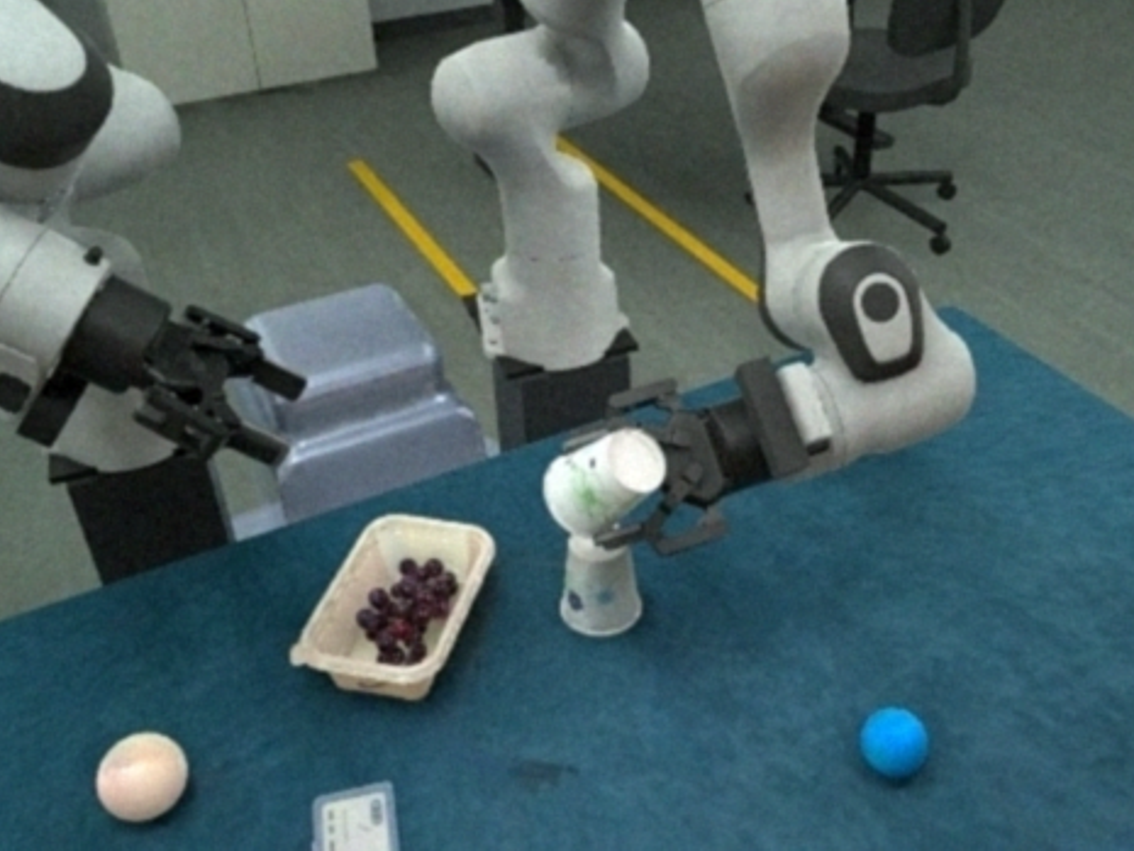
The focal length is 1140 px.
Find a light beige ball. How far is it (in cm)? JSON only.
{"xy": [128, 783], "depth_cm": 82.8}
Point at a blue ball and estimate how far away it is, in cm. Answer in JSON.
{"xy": [905, 749], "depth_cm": 85.9}
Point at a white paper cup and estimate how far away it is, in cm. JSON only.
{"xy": [598, 501], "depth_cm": 86.7}
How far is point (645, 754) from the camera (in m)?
0.906
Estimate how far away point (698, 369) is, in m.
2.712
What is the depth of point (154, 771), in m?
0.836
